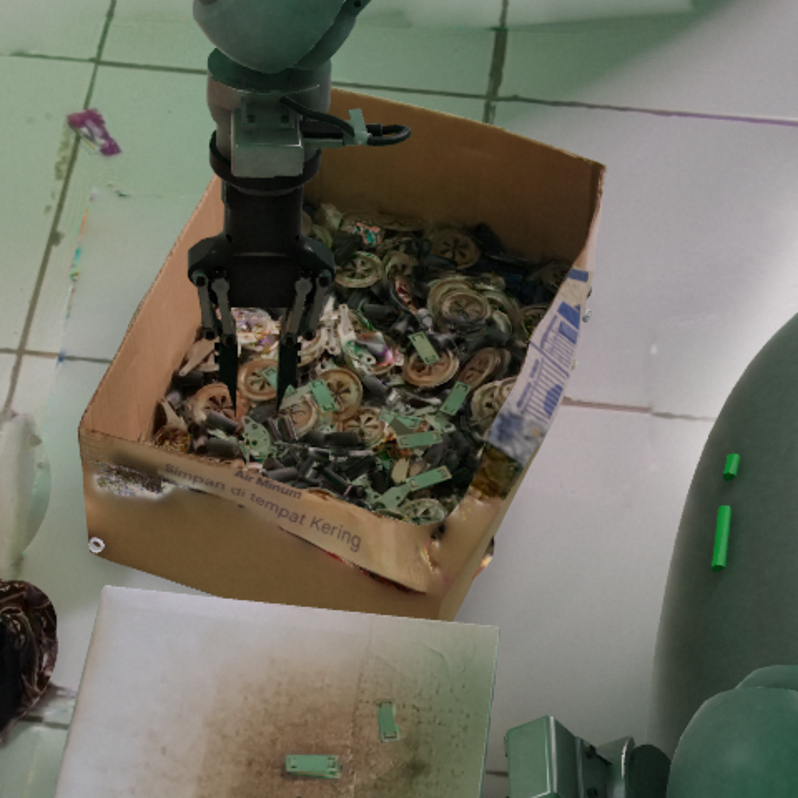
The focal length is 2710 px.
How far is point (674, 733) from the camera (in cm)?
143.0
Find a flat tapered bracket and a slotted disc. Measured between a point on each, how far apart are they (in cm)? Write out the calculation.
Flat tapered bracket: pixel (251, 434), depth ≈ 178.3 cm
Slotted disc: pixel (443, 311), depth ≈ 183.6 cm
Difference in the image plane ≈ 15.3 cm
Depth difference = 183.6 − 178.3 = 5.3 cm
Total distance = √(difference in the image plane² + depth difference²) = √(15.3² + 5.3²) = 16.2 cm
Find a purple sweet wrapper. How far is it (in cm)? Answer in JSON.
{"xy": [93, 125], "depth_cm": 201.7}
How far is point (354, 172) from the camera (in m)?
1.913
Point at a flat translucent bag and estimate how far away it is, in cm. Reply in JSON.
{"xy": [4, 522], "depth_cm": 176.6}
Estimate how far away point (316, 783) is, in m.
1.499
